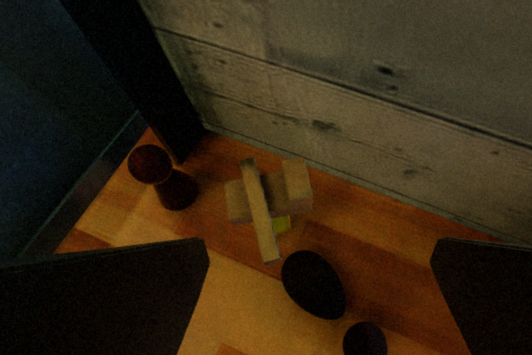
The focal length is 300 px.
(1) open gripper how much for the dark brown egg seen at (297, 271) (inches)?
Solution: 1.5 in
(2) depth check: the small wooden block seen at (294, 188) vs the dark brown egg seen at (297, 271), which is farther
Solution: the dark brown egg
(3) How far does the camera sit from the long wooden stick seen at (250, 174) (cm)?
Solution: 19.5 cm
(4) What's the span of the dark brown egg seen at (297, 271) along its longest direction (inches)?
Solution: 2.3 in
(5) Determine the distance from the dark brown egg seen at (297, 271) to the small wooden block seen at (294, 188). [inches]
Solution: 2.6 in
